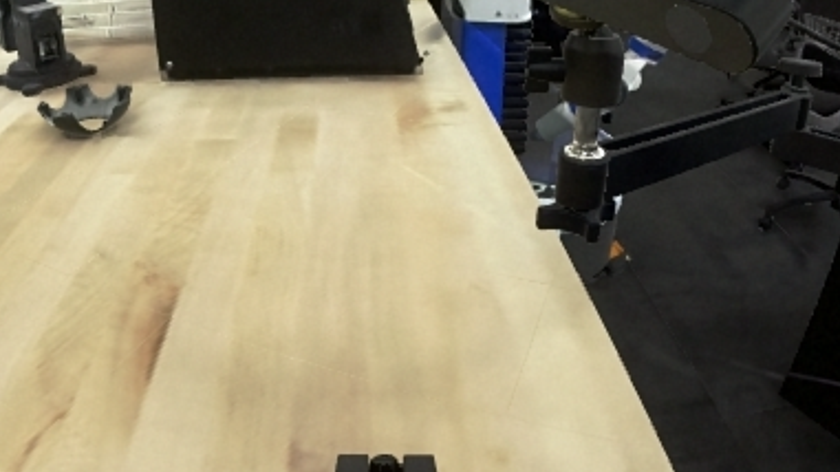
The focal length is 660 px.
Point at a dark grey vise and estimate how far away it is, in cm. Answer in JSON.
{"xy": [38, 25], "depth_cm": 80.1}
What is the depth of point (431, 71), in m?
0.88
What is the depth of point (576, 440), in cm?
31.1
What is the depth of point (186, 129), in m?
0.70
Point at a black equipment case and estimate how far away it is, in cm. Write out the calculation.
Pixel: (316, 23)
Opposite edges: (152, 14), (407, 7)
Size in the image = √((407 - 152)² + (14 - 7)²) = 255 px
Physical size ≈ 32.6 cm
Distance from the camera = focal length · physical size / size in the image = 660 · 32.6 / 255 = 84.4 cm
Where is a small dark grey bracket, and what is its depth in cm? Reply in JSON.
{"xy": [80, 95], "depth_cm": 73.4}
